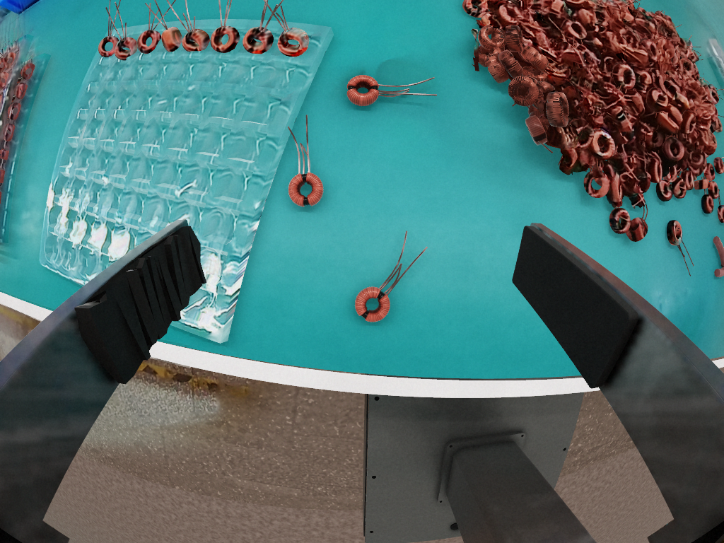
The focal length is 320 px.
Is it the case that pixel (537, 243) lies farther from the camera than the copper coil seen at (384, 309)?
no
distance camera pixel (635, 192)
about 22.9 cm
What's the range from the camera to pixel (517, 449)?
about 53.3 cm
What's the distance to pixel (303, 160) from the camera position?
about 23.9 cm
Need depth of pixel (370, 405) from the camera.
about 56.5 cm
